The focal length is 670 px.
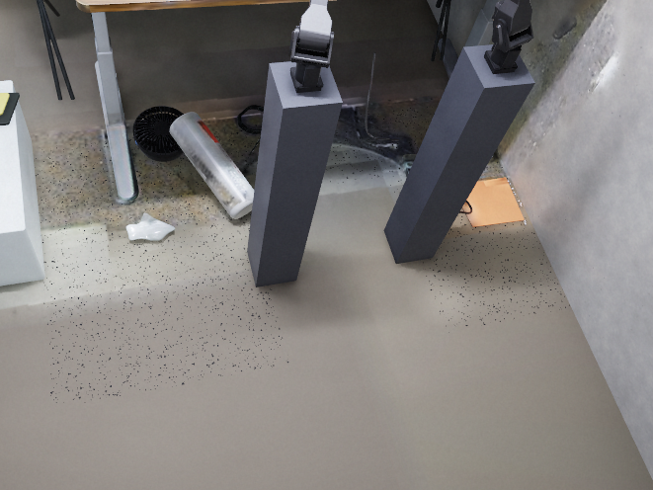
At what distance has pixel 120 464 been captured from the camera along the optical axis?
1877 millimetres

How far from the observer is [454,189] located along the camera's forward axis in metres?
2.02

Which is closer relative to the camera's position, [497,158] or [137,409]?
[137,409]

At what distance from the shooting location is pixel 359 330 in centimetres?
220.9

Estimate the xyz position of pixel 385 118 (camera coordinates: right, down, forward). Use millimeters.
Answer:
(238, -510, 2714)

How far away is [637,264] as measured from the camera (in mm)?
2041

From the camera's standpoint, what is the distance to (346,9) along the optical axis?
9.902 ft

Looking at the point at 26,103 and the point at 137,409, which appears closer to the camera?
the point at 137,409

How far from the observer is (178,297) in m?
2.17

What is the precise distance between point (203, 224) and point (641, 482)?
161.7cm

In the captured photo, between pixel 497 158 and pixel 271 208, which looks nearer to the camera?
pixel 271 208

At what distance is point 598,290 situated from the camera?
87.99 inches

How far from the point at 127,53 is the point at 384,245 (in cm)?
129.2

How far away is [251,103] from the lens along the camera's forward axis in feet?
8.67

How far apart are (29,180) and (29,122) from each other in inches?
15.87

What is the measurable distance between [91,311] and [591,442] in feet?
5.30

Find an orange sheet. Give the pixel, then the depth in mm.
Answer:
(491, 197), 2581 mm

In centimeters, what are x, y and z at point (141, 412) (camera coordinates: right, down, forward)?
(-53.9, 48.9, 196.0)
